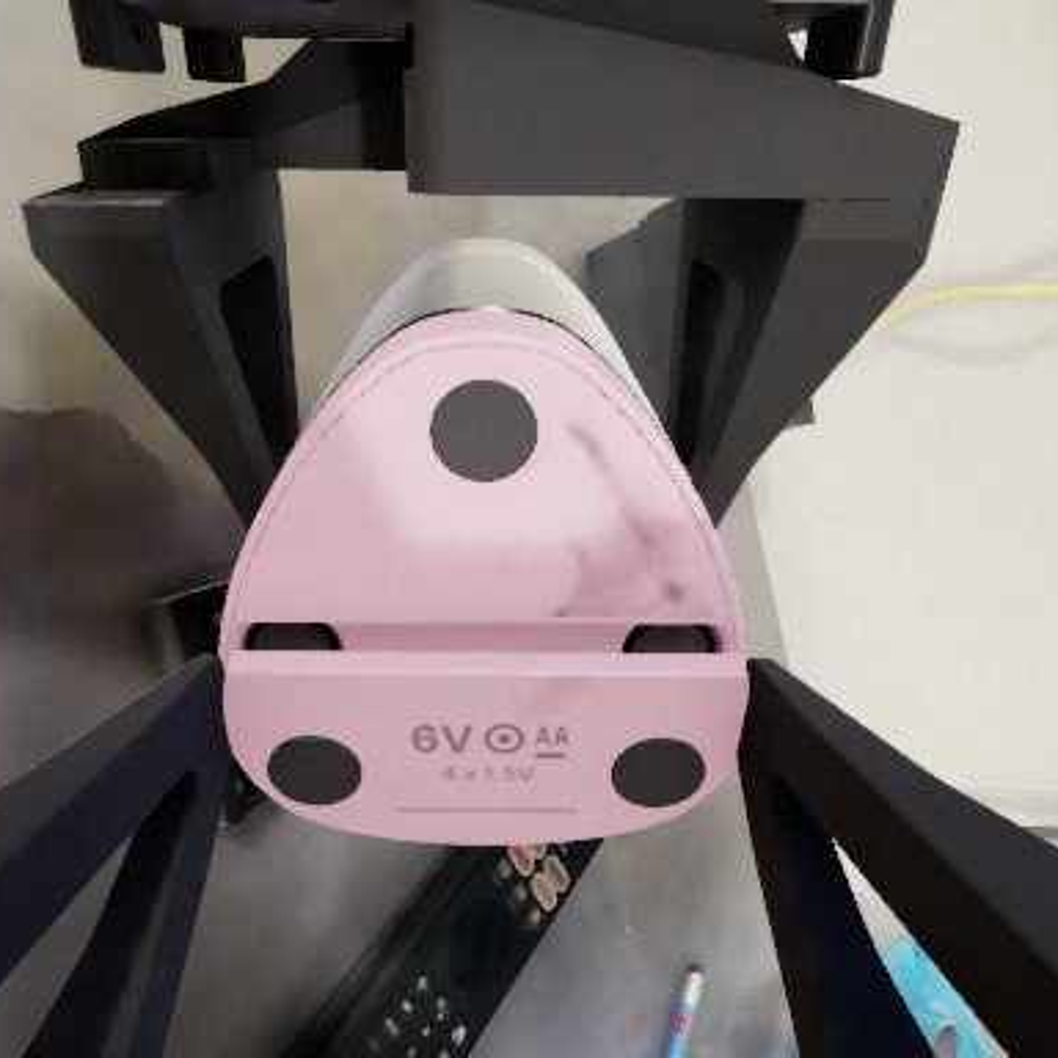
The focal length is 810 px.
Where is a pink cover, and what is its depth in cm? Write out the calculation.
Position in the image: (398, 772)
Endpoints: (231, 746), (735, 750)
Apparent span = √((735 − 231)² + (750 − 746)²) = 504 px
Real span ≈ 7.0 cm
Depth = focal length × real span ÷ apparent span = 810 × 7.0 ÷ 504 = 11.2 cm
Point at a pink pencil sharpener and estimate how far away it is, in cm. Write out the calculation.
Position in the image: (522, 475)
Endpoints: (270, 491), (691, 482)
Apparent span = √((691 − 270)² + (491 − 482)²) = 421 px
Real span ≈ 5.4 cm
Depth = focal length × real span ÷ apparent span = 810 × 5.4 ÷ 421 = 10.4 cm
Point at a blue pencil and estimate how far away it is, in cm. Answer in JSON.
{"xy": [684, 1020], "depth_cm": 37.0}
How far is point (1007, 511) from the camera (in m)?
0.410
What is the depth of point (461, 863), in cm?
29.8
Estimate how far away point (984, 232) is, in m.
0.396
